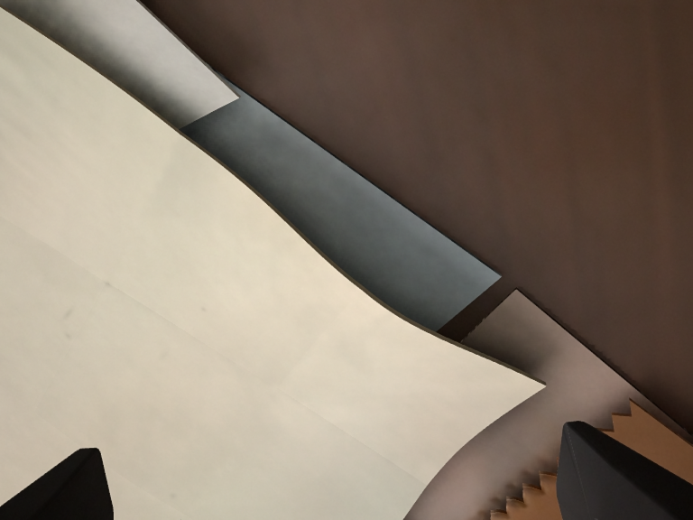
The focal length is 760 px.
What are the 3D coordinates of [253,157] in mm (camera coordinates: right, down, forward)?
(-26, -29, 214)

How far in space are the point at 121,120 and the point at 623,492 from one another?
159mm

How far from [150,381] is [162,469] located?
3.4 centimetres

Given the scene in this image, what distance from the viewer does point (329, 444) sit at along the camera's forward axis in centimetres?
24.5

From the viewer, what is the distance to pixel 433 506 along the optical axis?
260 mm

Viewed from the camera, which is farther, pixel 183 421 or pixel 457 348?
pixel 183 421

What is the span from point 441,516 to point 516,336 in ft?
0.257

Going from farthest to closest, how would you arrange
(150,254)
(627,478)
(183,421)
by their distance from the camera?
(183,421) > (150,254) > (627,478)

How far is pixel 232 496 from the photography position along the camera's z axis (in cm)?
25.8

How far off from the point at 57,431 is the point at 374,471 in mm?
109

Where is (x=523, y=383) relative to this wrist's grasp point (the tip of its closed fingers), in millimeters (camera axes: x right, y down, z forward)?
(52, 3, 100)

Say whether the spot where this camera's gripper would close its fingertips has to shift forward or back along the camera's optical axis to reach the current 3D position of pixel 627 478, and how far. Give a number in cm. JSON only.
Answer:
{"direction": "back", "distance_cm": 2.5}

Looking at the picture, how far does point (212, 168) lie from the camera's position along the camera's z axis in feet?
0.660

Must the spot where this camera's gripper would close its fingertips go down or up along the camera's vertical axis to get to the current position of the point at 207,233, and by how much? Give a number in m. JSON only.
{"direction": "up", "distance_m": 0.039}

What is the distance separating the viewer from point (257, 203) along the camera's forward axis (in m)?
0.201

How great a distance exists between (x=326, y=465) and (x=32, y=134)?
0.442ft

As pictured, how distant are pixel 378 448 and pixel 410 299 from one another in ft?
0.173

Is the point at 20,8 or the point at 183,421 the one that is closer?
the point at 20,8

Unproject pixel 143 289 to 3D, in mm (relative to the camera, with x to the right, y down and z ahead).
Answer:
(-61, 9, 232)

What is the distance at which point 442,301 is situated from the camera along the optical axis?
0.727 feet

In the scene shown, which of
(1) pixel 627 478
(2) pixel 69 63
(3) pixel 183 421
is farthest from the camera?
(3) pixel 183 421

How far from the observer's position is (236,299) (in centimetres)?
22.4

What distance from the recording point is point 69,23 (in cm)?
20.0

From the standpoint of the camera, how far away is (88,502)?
0.345 feet

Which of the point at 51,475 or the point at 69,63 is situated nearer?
the point at 51,475

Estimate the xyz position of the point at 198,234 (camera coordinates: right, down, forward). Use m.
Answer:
(-0.042, -0.007, 0.215)

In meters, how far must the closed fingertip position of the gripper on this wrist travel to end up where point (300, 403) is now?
0.127
